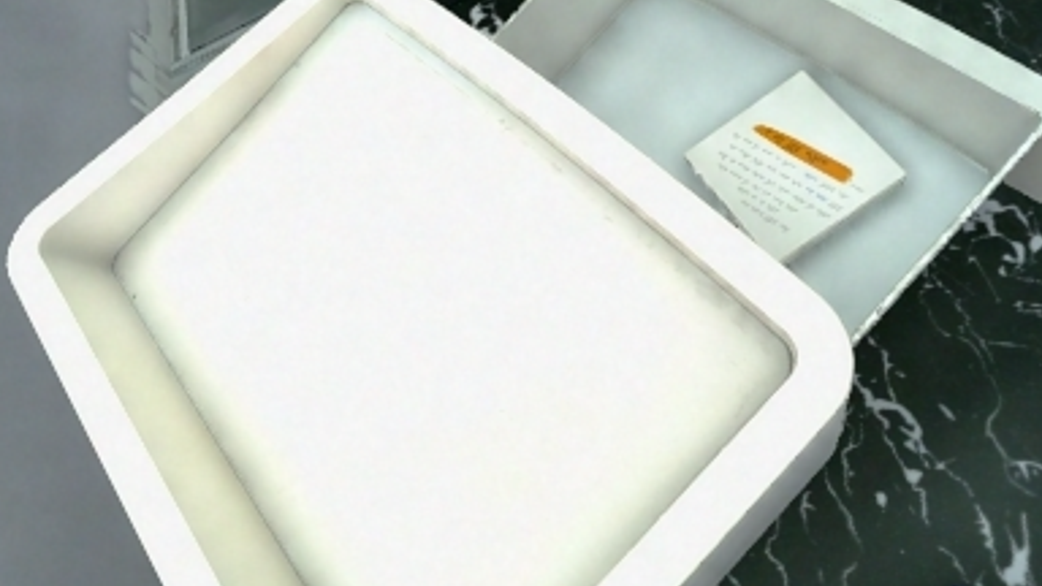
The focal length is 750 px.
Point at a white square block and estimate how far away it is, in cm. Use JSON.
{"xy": [831, 174], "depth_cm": 37.6}
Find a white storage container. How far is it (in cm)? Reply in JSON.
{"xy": [514, 492], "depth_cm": 23.7}
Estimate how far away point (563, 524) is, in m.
0.228
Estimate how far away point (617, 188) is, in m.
0.249
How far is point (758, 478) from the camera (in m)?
0.198
